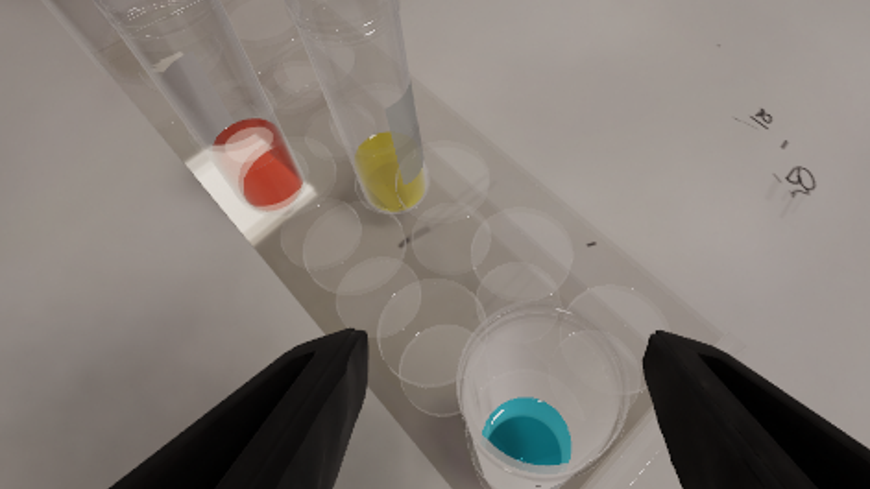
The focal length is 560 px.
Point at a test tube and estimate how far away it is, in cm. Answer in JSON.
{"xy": [551, 364], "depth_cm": 13.3}
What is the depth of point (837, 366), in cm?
22.1
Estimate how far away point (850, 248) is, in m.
0.248
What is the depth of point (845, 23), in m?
0.325
